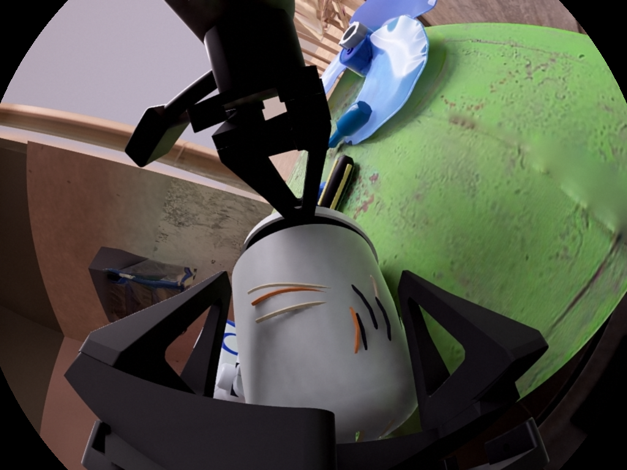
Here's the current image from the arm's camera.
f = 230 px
What is the depth value of the blue handled screwdriver at [358, 110]? Roughly is fine. 24 cm.
Can you tell how far point [359, 302] is from the camera? Roughly is fine. 11 cm.
Checking: how far is point [363, 322] from my camera right now? Roughly is fine. 10 cm.
Distance of point [304, 362] relative to point [436, 352]? Roughly is fine. 6 cm.
Give the depth of point [436, 352] relative to the camera. Roughly is fine. 9 cm.
